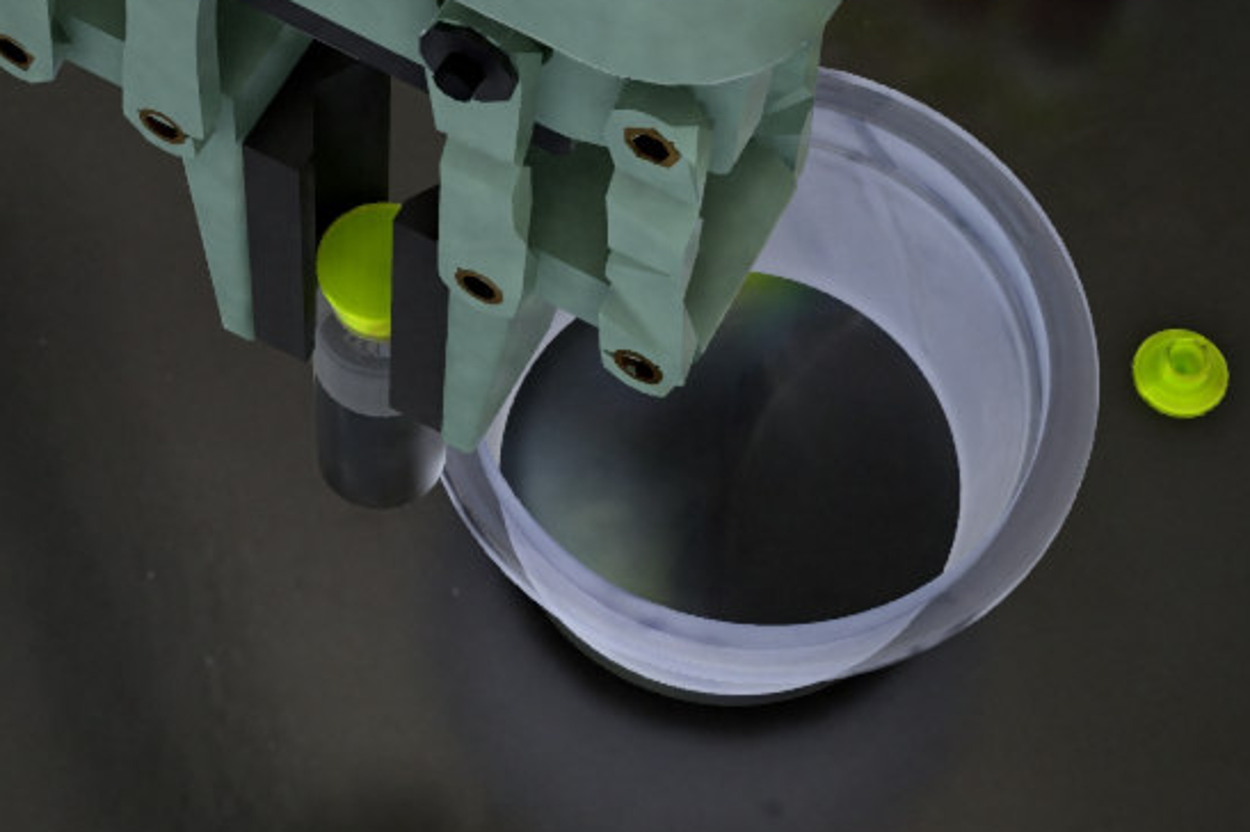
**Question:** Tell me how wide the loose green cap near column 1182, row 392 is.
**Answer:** Just about 0.6 in.

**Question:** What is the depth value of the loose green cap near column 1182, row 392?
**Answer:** 21.1 in from the camera.

